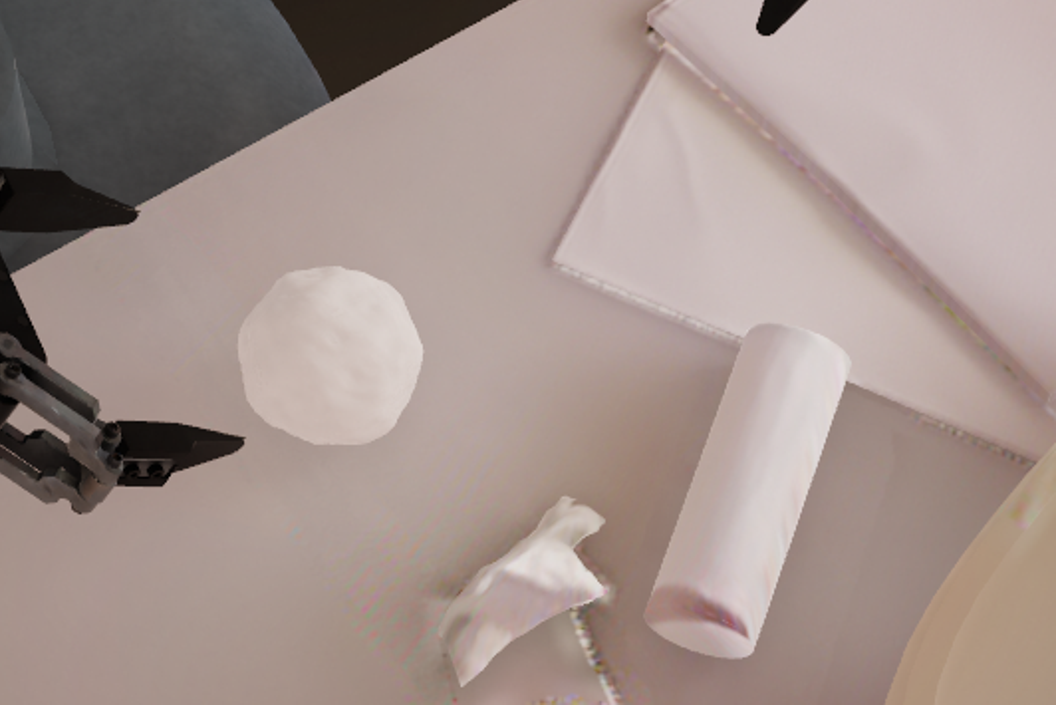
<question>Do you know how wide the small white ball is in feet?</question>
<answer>0.2</answer>
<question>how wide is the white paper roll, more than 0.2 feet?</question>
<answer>Nope.</answer>
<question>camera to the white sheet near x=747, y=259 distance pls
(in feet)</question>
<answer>5.0</answer>
